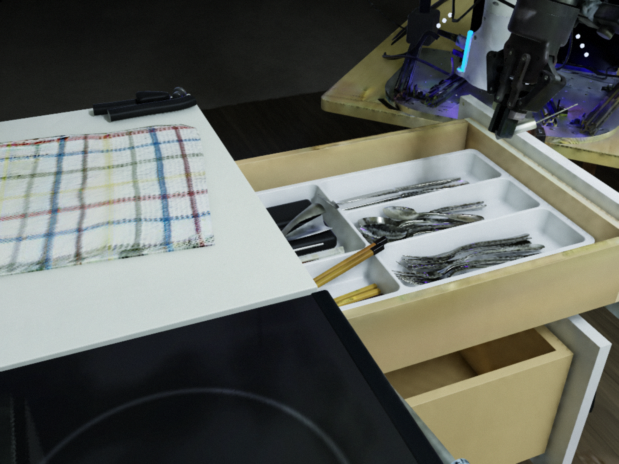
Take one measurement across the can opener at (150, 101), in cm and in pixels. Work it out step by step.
Physical size ≈ 13.2 cm
Edges: (93, 111), (191, 95)
Apparent size = sqrt((191 - 93)^2 + (111 - 95)^2) = 99 px
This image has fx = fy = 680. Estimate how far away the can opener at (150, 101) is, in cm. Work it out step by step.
Depth = focal length * physical size / apparent size = 680 * 13.2 / 99 = 90.7 cm
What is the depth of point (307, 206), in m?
0.98
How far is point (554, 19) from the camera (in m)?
0.80
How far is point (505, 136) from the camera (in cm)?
88.2
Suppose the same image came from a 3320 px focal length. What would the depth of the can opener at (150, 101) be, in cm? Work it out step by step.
Depth = focal length * physical size / apparent size = 3320 * 13.2 / 99 = 442.7 cm
